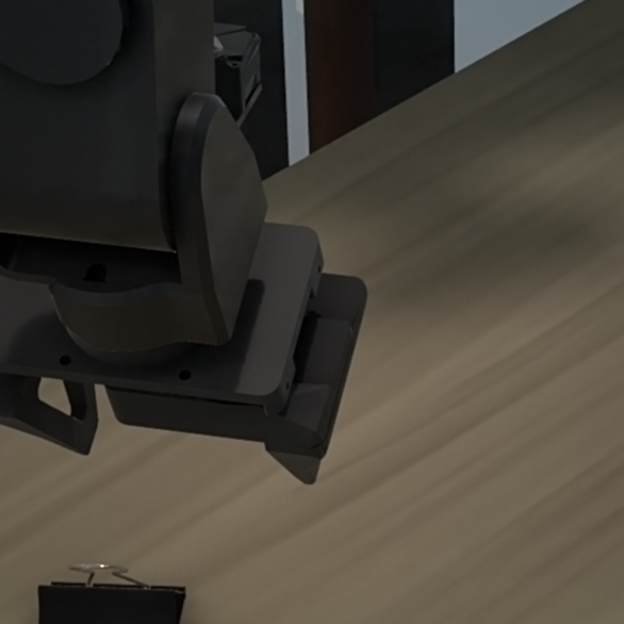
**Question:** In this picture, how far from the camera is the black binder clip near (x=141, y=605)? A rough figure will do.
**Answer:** 121 cm

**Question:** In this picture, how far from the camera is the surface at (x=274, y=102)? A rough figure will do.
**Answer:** 162 cm

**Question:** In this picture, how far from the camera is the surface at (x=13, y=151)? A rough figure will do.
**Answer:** 99 cm

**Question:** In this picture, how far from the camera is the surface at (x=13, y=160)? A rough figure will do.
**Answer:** 99 cm

